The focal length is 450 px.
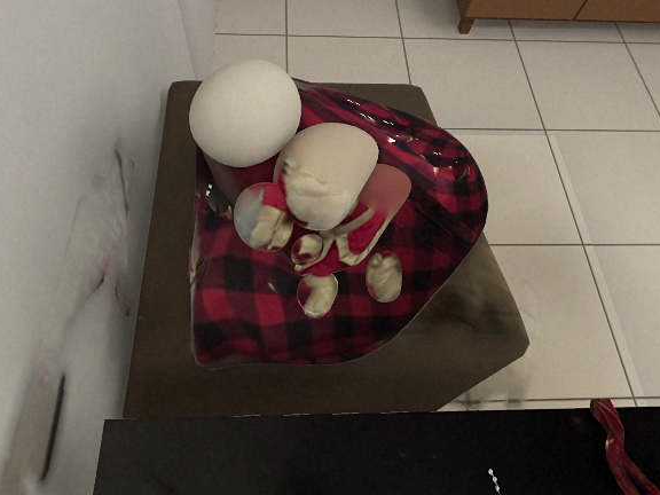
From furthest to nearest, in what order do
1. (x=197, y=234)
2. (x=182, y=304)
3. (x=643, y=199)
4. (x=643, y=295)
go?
(x=643, y=199)
(x=643, y=295)
(x=182, y=304)
(x=197, y=234)

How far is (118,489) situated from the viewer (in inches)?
16.02

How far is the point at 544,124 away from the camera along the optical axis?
1698 mm

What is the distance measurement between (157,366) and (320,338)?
265 millimetres

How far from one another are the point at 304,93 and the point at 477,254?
0.398 meters

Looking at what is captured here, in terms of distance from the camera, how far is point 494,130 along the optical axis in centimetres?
166.4

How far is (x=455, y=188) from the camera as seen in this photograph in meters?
0.766

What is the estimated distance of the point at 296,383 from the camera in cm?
67.5

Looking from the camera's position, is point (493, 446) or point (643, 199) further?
point (643, 199)

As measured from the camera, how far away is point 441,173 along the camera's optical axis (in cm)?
76.1

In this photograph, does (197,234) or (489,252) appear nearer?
(197,234)

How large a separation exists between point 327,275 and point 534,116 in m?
1.505

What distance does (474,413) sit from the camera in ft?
1.546

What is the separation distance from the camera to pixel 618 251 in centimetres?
148.4

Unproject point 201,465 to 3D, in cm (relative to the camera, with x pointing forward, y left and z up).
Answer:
(42.3, 12.3, -20.7)

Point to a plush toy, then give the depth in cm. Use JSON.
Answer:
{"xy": [313, 186], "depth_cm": 43.2}

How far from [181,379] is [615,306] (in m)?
1.298

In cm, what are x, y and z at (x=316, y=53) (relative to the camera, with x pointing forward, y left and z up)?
(175.7, 5.4, 75.4)
